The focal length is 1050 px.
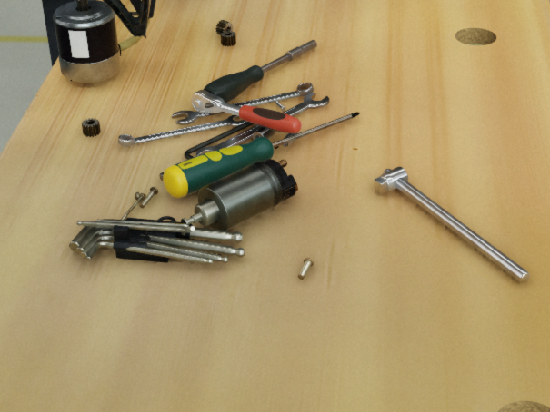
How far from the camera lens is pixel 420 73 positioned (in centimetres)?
121.7

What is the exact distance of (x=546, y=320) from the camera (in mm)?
855

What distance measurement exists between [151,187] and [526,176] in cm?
36.6

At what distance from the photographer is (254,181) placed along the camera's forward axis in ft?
3.143

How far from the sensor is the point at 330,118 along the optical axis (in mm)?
1134

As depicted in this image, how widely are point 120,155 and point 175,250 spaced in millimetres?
196

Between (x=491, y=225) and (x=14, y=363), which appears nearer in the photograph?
(x=14, y=363)

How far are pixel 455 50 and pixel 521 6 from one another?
0.522 feet

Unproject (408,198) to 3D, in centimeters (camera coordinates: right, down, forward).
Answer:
(12.7, -0.7, 100.5)

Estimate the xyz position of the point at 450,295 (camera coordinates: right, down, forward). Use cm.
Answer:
(14.7, 7.5, 88.4)

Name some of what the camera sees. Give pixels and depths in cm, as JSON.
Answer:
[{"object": "red handled ratchet wrench", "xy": [262, 119], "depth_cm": 107.8}]

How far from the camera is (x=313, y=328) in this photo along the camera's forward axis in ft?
2.799

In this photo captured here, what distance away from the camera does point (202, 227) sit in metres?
0.973

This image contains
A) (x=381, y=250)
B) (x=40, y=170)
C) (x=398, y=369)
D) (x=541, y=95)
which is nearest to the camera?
(x=398, y=369)

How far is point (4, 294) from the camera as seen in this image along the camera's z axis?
2.943ft

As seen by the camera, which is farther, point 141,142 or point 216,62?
point 216,62

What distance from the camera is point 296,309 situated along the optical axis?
87.2 centimetres

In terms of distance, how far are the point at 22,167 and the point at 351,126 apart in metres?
0.344
